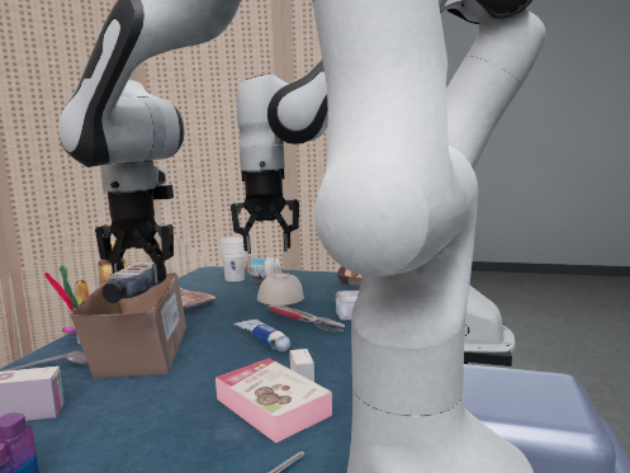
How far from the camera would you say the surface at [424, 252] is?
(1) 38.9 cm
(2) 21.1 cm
1
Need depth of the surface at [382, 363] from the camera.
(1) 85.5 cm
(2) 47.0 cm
2
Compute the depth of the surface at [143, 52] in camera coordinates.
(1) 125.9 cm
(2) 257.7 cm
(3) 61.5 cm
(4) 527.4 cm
3
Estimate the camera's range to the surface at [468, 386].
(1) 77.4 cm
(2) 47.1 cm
1
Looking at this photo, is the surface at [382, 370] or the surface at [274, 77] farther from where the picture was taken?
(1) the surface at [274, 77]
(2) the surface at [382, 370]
1
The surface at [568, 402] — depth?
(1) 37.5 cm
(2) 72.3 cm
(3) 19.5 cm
2
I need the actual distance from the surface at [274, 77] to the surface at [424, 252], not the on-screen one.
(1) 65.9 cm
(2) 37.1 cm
1
